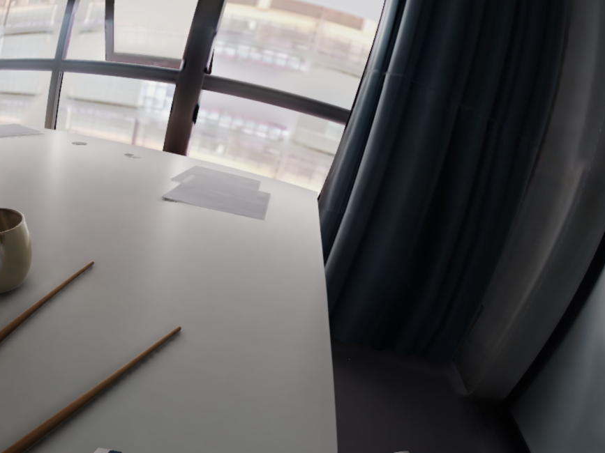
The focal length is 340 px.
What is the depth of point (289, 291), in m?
0.399
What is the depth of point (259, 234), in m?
0.542
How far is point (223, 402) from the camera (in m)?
0.227
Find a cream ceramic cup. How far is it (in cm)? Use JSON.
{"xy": [5, 261], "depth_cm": 23.4}
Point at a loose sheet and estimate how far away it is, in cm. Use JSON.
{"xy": [176, 193], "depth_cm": 62.7}
